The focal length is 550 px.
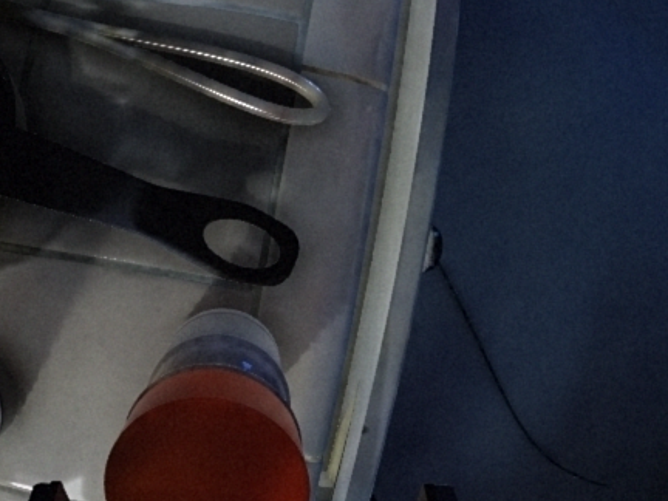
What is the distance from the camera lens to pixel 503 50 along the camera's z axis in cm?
119.4

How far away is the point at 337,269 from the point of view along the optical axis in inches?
8.58

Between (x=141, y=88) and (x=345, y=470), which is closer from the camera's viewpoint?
(x=141, y=88)

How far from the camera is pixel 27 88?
19.6 centimetres

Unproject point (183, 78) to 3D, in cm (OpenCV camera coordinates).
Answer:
(-5.6, -6.6, 19.7)

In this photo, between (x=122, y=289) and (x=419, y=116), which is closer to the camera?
(x=122, y=289)

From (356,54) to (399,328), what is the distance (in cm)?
13.9

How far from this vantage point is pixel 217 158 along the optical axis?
21.0 centimetres

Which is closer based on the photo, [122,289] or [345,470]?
[122,289]

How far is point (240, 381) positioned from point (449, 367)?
3.770ft

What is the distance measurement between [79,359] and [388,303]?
15.3 centimetres

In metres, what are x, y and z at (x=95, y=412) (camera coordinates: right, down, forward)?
(-0.098, 0.067, 0.207)

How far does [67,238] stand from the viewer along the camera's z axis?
0.20m

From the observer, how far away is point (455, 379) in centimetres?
121.4

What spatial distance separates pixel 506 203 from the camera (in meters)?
1.21

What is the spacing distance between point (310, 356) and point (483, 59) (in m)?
1.14

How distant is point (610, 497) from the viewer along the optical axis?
1.32 m

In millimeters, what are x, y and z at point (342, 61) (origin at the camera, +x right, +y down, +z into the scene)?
(5, -77, 216)

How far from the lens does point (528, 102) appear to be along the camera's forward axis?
1.21 m

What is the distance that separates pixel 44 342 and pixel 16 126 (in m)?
0.09

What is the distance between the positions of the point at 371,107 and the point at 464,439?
3.822 ft
